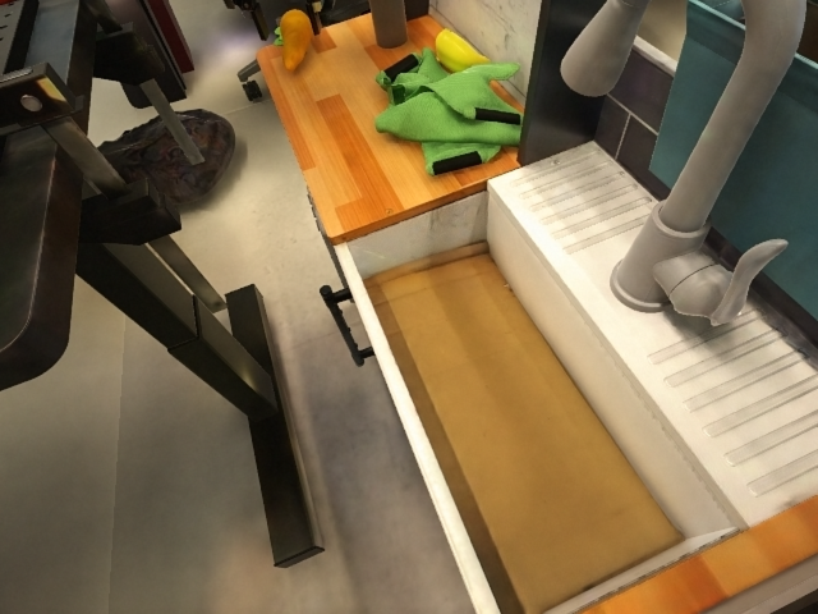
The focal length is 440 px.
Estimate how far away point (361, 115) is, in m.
0.506
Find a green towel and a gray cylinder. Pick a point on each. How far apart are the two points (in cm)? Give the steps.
Green towel: pixel (455, 128), depth ~ 44.0 cm
Gray cylinder: pixel (384, 22), depth ~ 55.1 cm
Gap across the image ~ 19.4 cm
Depth gap = 55.1 - 44.0 = 11.1 cm
Total distance = sqrt(gap across the image**2 + depth gap**2) = sqrt(19.4**2 + 11.1**2) = 22.4 cm
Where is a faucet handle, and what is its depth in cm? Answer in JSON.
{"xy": [706, 292], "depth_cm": 26.7}
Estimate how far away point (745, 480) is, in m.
0.261
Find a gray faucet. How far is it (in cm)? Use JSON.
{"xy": [733, 119], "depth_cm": 21.3}
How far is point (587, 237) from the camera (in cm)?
37.2
